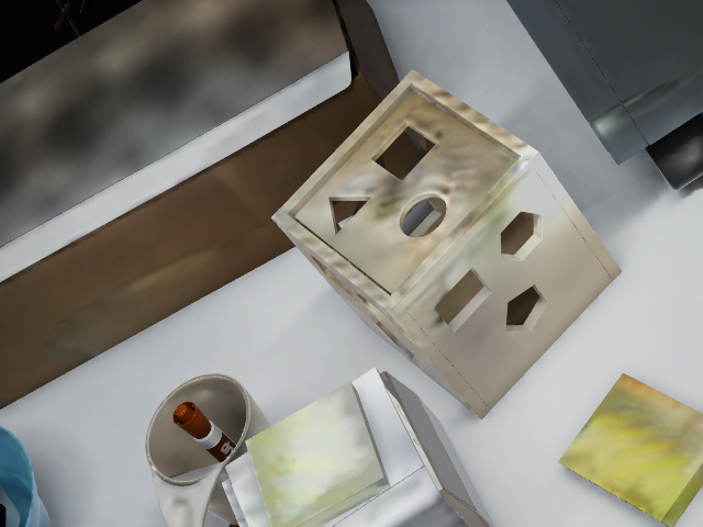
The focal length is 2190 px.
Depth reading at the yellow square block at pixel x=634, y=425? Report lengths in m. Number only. 1.41
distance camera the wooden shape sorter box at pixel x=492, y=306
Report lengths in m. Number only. 1.45
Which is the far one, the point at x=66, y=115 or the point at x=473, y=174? point at x=66, y=115
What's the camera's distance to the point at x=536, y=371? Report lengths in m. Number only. 1.49
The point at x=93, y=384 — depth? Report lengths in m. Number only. 1.69
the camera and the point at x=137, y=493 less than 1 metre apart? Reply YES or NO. NO
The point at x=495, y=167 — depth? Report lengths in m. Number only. 1.42
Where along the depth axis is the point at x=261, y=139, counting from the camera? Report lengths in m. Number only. 1.58
